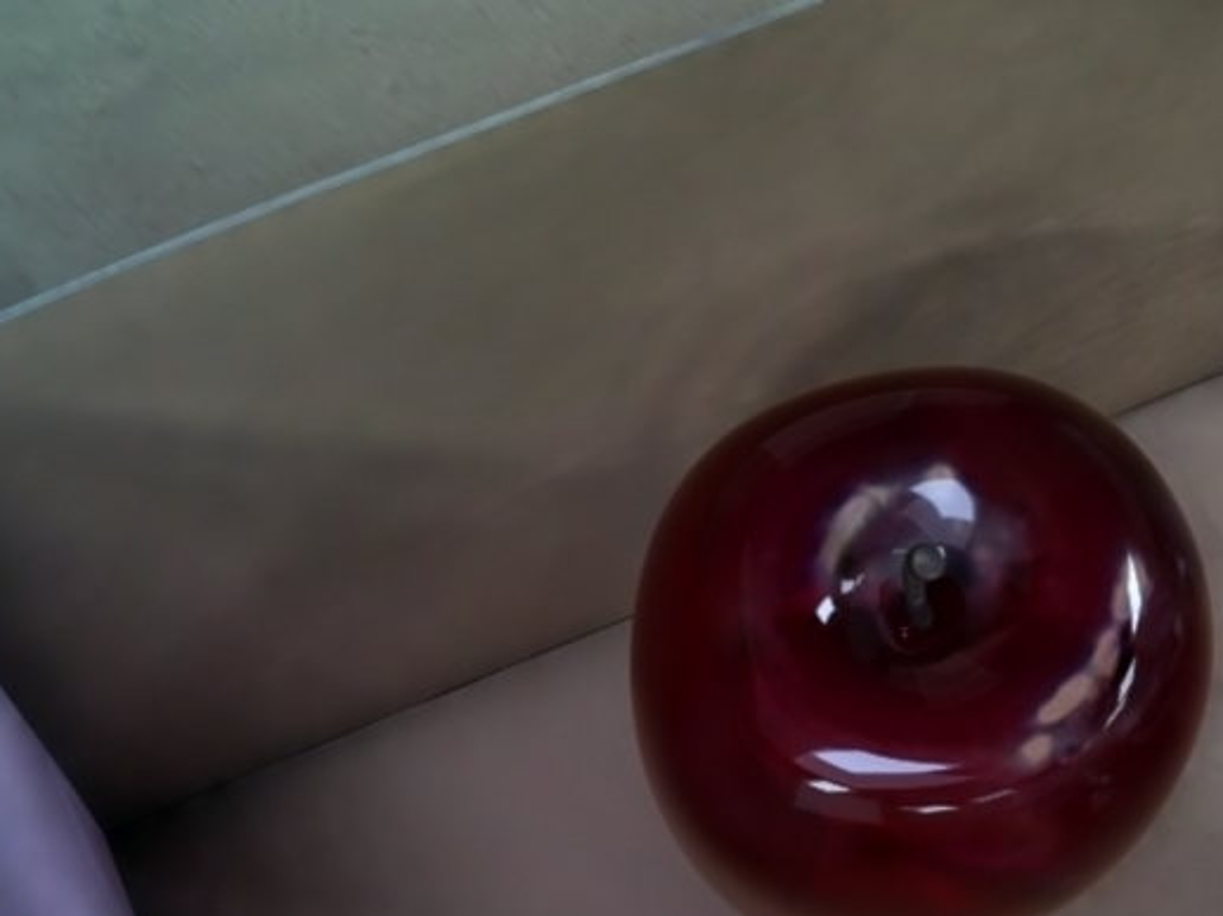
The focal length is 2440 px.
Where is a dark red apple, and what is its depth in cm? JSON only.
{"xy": [866, 557], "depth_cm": 30.5}
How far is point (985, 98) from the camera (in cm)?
32.7
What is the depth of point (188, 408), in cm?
30.7
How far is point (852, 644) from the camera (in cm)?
30.3
